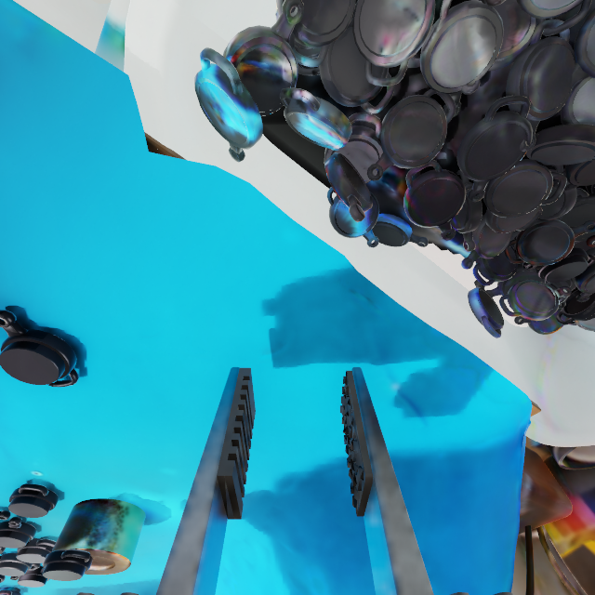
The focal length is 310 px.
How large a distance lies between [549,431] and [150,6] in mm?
279

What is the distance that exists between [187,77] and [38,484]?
0.762 ft

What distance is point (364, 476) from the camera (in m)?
0.08

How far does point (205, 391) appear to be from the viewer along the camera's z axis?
147mm

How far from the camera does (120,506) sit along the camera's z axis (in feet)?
0.67

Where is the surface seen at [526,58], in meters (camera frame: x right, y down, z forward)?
(0.080, -0.083, 0.109)

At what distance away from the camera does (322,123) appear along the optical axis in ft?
0.36

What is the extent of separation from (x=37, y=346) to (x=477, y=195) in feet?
0.62

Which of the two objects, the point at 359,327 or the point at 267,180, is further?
the point at 267,180

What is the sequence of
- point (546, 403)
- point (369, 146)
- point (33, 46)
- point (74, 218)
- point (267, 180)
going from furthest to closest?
point (546, 403) > point (267, 180) > point (369, 146) > point (74, 218) > point (33, 46)

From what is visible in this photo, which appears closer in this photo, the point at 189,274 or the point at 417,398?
the point at 189,274

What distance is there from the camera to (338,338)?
5.21 inches

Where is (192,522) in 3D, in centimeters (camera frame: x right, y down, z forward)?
(-2.4, 5.1, 7.2)

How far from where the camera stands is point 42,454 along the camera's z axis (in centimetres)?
17.1

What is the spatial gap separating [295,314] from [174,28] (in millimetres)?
92

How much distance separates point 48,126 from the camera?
0.274 feet

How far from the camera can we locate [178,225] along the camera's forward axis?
3.95 inches
